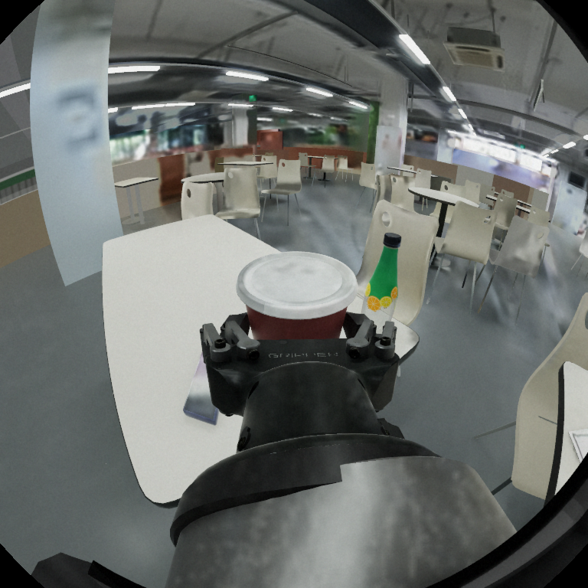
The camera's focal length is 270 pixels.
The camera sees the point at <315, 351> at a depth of 0.127 m.
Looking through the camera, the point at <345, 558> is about 0.019 m away.
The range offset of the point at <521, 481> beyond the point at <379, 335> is 0.250 m.
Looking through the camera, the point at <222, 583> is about 0.018 m away.
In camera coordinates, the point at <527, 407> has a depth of 0.637 m.
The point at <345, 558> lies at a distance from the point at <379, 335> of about 0.153 m.
